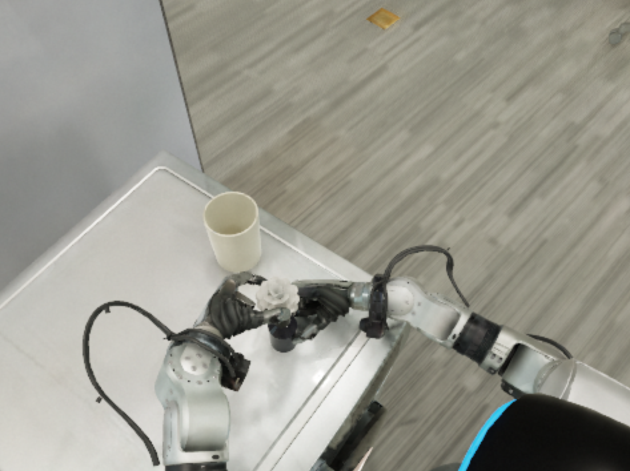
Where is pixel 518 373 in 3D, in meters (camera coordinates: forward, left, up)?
(0.637, -0.240, -0.164)

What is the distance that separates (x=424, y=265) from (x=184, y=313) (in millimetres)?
1181

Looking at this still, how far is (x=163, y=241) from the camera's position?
88.5 cm

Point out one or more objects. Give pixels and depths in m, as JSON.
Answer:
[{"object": "cup", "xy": [232, 224], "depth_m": 0.863}, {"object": "artificial flower", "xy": [272, 290], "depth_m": 0.649}]

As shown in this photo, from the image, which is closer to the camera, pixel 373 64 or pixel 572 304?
pixel 572 304

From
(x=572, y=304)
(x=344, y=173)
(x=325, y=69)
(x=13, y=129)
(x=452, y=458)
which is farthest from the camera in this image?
(x=325, y=69)

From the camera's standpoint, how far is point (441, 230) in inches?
75.66

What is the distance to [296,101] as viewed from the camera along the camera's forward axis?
7.496 feet

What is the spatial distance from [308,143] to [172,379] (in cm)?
174.0

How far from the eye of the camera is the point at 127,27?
1.046 meters

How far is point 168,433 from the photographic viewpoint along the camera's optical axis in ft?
1.531

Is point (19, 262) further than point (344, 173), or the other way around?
point (344, 173)

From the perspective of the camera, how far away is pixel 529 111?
89.07 inches

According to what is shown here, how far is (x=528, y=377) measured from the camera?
2.059ft

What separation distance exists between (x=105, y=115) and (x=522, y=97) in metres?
1.797

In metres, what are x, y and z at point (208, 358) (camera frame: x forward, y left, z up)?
(0.528, 0.110, -0.126)

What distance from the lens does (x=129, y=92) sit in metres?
1.145

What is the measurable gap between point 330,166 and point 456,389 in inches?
37.28
